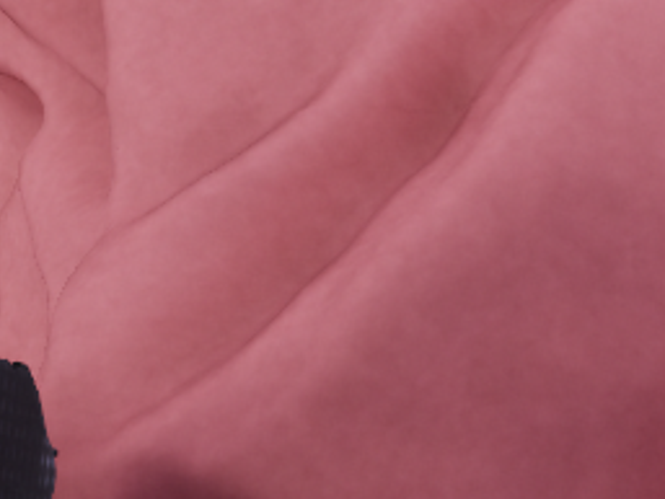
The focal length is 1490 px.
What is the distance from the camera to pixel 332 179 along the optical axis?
0.450 feet

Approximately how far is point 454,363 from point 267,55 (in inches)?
1.52

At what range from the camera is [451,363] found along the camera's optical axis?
0.125 meters

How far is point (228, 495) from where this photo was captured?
12.4cm

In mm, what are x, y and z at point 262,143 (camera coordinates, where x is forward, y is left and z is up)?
(138, 6, 10)

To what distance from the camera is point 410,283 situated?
123mm

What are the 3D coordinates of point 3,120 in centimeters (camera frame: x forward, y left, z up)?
(19.3, 4.1, 1.6)

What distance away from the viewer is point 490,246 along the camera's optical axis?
0.125 m

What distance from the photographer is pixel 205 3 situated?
0.146 m

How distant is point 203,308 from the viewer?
0.136 metres

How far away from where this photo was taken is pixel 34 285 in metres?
0.175

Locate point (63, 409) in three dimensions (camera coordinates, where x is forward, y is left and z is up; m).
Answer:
(0.136, 0.024, -0.014)

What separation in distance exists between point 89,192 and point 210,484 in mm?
43

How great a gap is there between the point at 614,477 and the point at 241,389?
0.109ft

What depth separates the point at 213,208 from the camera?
137mm

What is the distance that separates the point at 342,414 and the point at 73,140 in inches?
2.13
